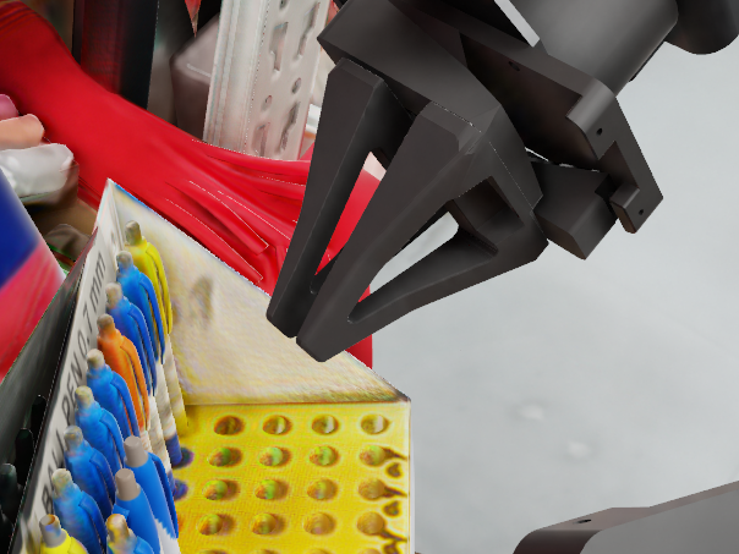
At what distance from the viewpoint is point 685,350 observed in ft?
4.101

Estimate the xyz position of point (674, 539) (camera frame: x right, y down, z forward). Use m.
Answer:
(0.037, 0.032, 0.160)

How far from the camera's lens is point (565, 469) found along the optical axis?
3.652 feet

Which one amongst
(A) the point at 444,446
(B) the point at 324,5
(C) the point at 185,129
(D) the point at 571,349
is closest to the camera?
(B) the point at 324,5

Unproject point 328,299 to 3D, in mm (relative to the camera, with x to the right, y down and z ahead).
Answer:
(-12, 6, 373)

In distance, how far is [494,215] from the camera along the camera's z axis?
39.0 centimetres

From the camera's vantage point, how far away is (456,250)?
399mm

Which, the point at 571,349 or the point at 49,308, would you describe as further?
the point at 571,349

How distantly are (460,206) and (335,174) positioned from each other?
0.121ft

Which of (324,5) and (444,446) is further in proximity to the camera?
(444,446)

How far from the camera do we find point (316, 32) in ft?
2.682

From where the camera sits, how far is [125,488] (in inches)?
13.91

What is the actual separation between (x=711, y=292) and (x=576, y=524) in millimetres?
1197

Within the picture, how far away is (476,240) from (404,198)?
0.044m

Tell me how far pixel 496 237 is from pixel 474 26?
0.062 m

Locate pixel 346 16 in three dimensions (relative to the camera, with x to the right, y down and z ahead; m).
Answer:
(-0.007, -0.077, 0.390)

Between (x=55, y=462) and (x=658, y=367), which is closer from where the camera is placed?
(x=55, y=462)

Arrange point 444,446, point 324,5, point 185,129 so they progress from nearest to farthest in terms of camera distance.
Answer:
point 324,5
point 185,129
point 444,446

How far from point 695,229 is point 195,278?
1.005 meters

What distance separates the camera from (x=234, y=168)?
0.811m

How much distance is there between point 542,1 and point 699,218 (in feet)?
3.527

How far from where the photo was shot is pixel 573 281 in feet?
4.231

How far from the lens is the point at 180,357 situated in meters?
0.495
